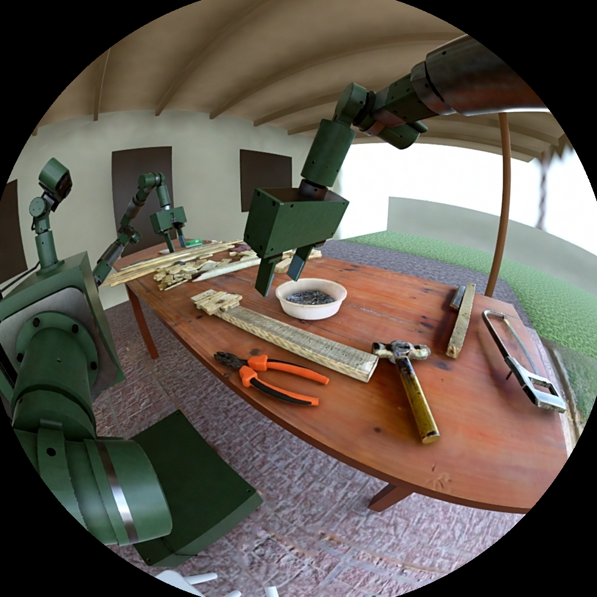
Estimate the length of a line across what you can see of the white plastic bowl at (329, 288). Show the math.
True size ≈ 15.0 cm
Edges: (278, 298), (344, 298)
Size in the image = 344 - 278 = 66 px
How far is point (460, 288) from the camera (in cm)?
61.1
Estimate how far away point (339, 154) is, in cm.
20.4
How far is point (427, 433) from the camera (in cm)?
19.3
